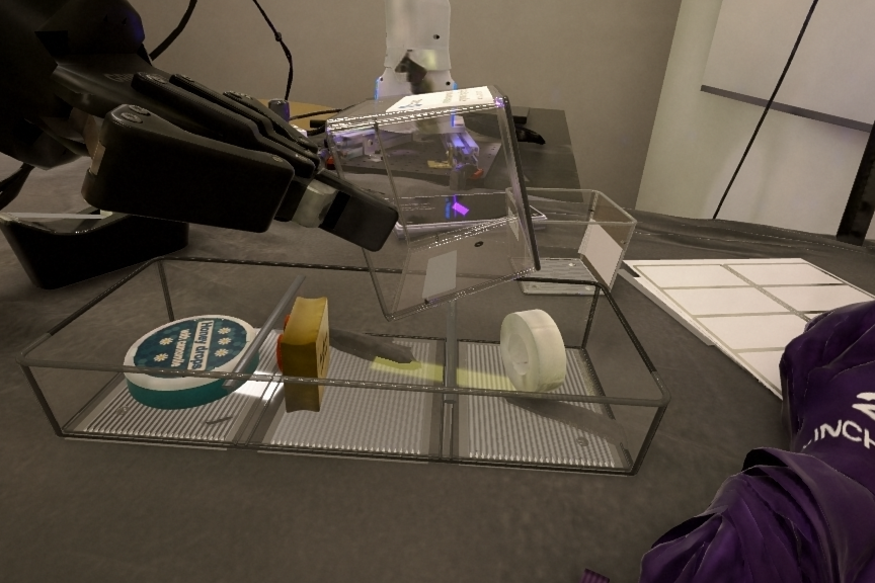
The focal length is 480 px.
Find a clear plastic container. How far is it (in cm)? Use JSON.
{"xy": [419, 145], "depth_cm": 20.1}
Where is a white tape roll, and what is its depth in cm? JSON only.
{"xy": [527, 365], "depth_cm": 32.0}
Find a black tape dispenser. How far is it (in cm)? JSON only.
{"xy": [82, 235], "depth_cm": 41.7}
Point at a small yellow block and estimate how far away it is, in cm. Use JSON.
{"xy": [312, 357], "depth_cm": 27.4}
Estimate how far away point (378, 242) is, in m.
0.208
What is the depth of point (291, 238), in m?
0.543
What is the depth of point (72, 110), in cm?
15.5
